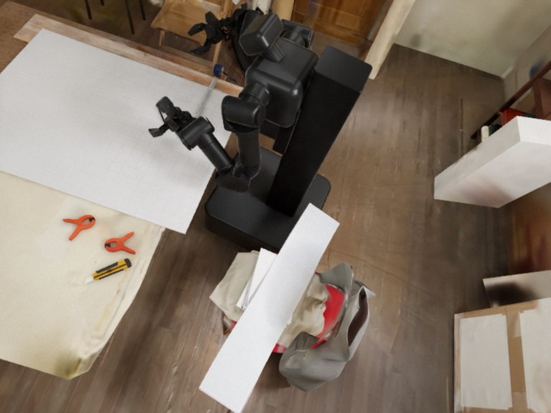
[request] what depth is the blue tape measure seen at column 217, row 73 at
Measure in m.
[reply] Somewhere near 1.92 m.
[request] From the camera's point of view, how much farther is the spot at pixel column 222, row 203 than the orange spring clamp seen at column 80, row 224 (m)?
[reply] Roughly 0.62 m.
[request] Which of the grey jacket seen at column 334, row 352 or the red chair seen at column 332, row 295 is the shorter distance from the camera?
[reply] Going with the grey jacket.
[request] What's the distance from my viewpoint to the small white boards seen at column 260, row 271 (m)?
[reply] It's about 1.72 m away.
